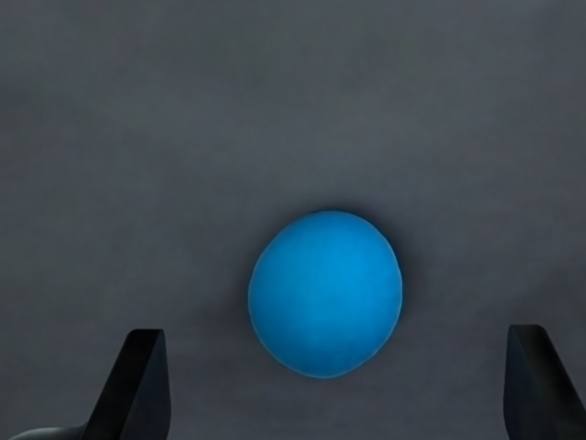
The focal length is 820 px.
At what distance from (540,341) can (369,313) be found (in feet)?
0.114

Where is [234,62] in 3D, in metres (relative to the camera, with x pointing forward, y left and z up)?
(0.161, 0.011, 0.031)

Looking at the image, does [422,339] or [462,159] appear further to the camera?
[422,339]

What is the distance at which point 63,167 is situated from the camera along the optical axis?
17.5cm

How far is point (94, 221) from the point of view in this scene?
0.598ft

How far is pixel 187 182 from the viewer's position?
0.175m

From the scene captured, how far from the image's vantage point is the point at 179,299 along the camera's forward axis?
0.195m

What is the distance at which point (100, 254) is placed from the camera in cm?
18.7

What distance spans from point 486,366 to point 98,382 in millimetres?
99

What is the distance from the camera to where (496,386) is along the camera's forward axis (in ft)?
0.700

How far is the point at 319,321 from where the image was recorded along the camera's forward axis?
0.527 feet

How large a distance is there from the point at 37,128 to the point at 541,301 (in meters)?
0.122

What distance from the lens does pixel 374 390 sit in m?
0.212

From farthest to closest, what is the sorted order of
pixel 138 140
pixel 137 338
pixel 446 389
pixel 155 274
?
pixel 446 389, pixel 155 274, pixel 138 140, pixel 137 338

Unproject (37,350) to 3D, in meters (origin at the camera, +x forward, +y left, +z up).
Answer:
(0.205, 0.063, -0.032)

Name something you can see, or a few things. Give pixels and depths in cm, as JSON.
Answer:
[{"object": "blue ball", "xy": [340, 284], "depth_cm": 15.9}]

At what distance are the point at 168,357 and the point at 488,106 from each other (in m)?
0.101

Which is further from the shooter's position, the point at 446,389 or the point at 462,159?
the point at 446,389
